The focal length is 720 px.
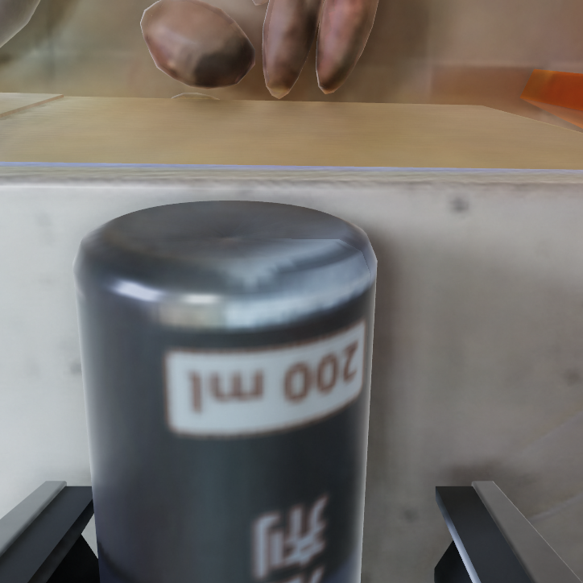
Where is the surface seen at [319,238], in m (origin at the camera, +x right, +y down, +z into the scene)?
(0.004, -0.008, 0.114)

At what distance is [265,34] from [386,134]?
32.7 centimetres

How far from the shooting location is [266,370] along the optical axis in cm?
10.2

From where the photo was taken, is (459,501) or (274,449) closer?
(274,449)

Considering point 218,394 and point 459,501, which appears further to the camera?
point 459,501

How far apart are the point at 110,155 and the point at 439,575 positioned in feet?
1.069

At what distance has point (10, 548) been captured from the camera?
12.0cm

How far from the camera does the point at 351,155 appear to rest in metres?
0.436

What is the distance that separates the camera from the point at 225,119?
2.003 ft

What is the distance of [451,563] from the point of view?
5.59 inches

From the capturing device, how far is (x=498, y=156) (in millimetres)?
445

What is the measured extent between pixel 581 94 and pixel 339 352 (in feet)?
2.362

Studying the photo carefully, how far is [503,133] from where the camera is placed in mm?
566

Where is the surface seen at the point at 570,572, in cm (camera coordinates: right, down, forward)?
(4.2, 4.2, 10.8)

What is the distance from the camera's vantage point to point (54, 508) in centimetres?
13.7

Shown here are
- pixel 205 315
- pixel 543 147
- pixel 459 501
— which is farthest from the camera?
pixel 543 147

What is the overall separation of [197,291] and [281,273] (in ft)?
0.039
